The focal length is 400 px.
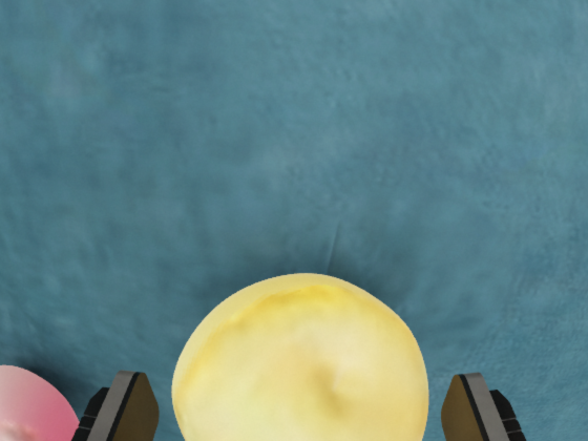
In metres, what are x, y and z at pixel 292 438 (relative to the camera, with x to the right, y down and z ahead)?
(-0.001, 0.047, 0.077)

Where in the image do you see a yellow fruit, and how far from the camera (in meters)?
[355,398], 0.085 meters

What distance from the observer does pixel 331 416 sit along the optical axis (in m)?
0.082

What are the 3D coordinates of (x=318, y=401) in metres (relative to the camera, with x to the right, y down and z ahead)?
(0.005, 0.041, 0.083)

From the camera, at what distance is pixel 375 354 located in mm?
90

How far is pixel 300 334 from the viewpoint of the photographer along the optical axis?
3.43 inches

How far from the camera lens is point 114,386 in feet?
0.295

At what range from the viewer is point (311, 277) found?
3.97 inches

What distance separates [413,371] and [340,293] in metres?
0.028

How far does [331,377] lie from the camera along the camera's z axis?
8.7 cm

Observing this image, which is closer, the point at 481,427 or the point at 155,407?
the point at 481,427

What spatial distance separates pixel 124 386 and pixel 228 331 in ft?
0.110

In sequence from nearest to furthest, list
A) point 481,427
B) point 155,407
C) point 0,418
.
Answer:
point 481,427 → point 155,407 → point 0,418

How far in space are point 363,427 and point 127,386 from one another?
6.0 centimetres

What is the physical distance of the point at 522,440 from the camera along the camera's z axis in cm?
7.4

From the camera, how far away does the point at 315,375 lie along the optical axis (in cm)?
8.5

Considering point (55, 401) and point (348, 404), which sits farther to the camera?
point (55, 401)
